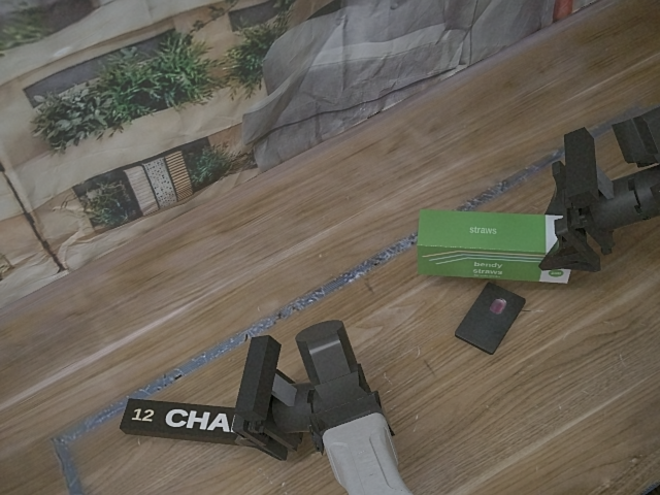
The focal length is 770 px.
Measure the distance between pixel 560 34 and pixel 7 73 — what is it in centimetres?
95.7

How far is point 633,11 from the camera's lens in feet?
4.65

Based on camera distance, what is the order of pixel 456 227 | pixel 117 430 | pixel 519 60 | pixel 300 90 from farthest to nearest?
pixel 519 60 > pixel 300 90 > pixel 117 430 > pixel 456 227

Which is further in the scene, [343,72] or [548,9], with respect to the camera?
[548,9]

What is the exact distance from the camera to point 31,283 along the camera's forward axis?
1245mm

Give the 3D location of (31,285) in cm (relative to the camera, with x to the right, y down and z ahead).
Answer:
(-48.4, 6.1, 124.9)

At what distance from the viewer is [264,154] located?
129.1 centimetres

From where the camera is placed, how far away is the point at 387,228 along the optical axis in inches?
47.80

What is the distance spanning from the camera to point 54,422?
110.3 cm

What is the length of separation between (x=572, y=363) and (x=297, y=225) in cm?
47.3

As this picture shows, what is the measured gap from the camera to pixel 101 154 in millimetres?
1116

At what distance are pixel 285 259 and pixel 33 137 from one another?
0.41m

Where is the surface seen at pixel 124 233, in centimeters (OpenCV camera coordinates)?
(-33.8, -2.3, 126.6)

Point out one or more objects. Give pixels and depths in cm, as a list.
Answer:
- black card holder (503, 305): 109.6 cm
- black box (175, 417): 101.5 cm
- green box (463, 251): 99.7 cm

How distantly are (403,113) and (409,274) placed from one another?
33.7 cm

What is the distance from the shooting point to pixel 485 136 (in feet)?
4.25

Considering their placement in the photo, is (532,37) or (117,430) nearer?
(117,430)

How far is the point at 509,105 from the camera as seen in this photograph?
4.353 feet
